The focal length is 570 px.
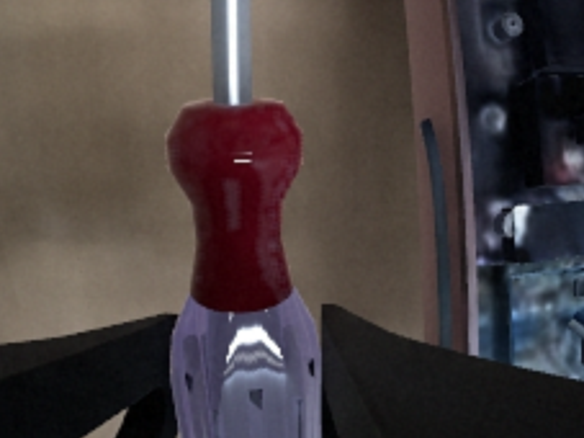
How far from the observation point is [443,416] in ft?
0.097

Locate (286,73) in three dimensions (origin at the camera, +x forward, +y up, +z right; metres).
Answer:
(0.196, 0.051, -0.002)

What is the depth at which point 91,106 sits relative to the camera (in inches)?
7.50

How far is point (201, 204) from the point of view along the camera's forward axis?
0.074 m

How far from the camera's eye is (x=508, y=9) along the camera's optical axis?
0.411 feet

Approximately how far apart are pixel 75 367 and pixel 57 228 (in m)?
0.162

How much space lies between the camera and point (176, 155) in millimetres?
71

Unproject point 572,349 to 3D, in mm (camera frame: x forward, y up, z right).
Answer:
(123, -33, 66)

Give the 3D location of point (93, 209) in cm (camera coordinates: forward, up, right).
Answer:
(20.3, 0.2, -7.3)

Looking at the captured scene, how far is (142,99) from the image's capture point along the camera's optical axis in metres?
0.192

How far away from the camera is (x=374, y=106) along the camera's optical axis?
20.4cm

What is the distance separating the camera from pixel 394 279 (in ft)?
0.749

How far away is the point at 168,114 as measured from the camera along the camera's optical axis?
0.195m
